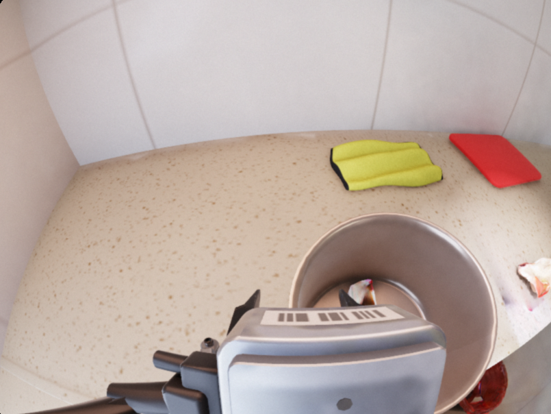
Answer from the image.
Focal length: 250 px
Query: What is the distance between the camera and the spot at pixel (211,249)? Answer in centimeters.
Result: about 38.5 centimeters
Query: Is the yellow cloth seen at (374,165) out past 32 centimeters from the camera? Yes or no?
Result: yes
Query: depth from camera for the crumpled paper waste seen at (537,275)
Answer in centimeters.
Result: about 25.5 centimeters
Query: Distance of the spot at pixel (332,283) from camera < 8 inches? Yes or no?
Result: no
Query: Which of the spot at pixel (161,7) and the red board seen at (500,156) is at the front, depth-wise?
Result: the spot at pixel (161,7)
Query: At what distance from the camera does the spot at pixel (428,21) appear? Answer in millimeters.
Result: about 382 millimeters
